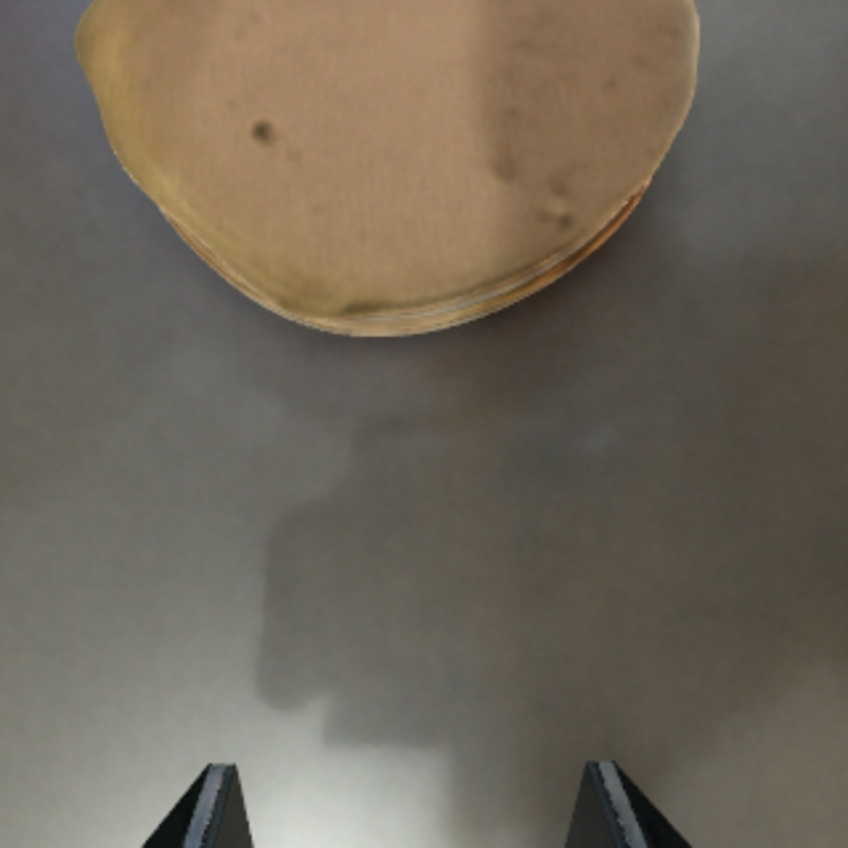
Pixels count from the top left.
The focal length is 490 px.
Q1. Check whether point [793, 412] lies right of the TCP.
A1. yes

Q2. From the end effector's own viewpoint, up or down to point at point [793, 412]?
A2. The gripper, to aim squarely at point [793, 412], must move in the image up.

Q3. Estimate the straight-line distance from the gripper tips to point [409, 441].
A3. From the end effector fingertips to point [409, 441] it is 76 millimetres.

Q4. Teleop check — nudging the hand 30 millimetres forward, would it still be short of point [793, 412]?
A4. yes

